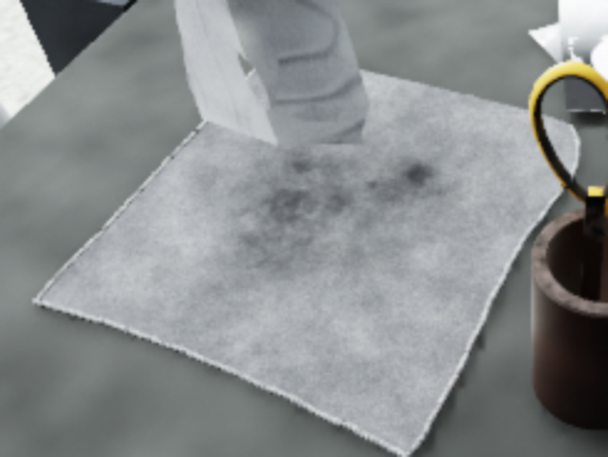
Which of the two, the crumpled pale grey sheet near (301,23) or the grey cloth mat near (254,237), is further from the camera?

the grey cloth mat

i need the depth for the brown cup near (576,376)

It's about 50.8 centimetres away.

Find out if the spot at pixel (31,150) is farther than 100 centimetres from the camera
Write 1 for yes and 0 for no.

0

